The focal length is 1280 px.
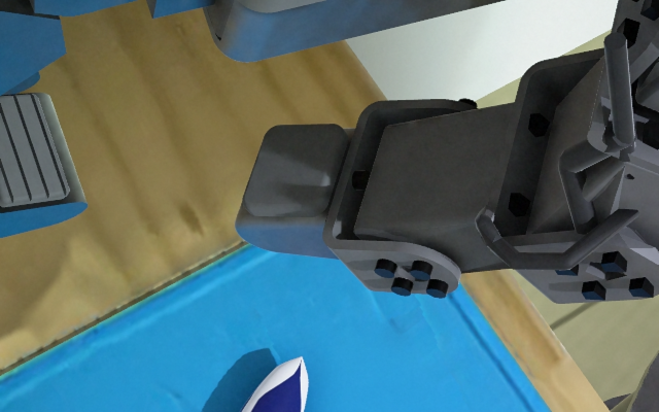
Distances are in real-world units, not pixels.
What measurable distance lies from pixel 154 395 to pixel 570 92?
193 mm

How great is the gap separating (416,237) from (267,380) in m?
0.149

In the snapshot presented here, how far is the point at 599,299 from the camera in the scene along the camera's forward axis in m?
0.208

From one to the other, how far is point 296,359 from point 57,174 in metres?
0.147

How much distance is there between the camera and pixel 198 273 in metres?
0.390

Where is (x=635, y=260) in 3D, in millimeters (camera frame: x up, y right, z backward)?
(-8, 47, -196)

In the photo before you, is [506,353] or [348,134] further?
[506,353]

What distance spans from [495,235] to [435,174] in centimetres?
2.8

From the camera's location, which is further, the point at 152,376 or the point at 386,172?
the point at 152,376

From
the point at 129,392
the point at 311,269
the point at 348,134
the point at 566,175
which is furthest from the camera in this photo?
the point at 311,269

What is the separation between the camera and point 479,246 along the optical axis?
0.736 feet

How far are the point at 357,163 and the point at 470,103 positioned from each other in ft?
0.078

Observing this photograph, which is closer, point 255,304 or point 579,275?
point 579,275

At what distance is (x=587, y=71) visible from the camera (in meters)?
0.218

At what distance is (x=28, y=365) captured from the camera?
37.0 cm

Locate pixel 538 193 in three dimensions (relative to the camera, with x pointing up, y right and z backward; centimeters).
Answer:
(0.2, 3.5, -21.5)

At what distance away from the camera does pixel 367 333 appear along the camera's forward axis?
1.278 ft

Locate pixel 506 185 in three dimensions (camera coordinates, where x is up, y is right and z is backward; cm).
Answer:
(0.3, 2.9, -21.4)

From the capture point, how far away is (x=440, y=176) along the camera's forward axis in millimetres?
226

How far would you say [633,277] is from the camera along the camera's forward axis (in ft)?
0.662

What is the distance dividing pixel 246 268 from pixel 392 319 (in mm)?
47

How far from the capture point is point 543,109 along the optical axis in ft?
0.735

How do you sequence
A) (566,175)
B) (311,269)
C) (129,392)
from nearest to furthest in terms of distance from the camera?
(566,175) < (129,392) < (311,269)
